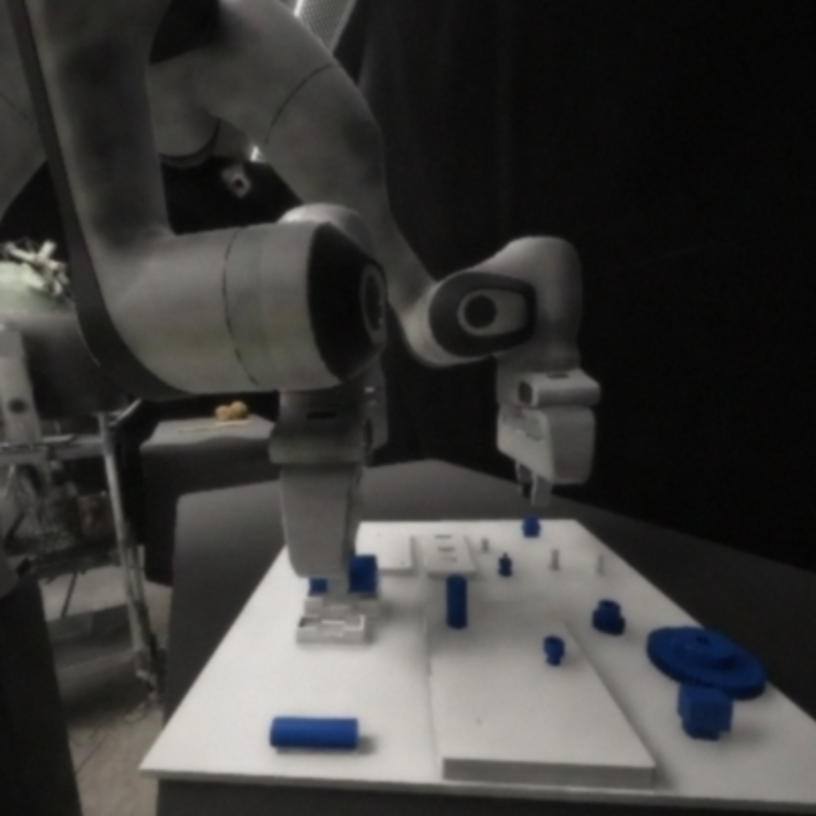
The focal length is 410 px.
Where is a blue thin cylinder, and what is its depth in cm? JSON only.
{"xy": [291, 729], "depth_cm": 23.5}
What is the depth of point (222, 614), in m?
0.392
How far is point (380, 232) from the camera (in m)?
0.500
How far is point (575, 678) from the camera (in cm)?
26.3
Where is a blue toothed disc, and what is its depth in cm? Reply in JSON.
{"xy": [676, 650], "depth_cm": 28.6}
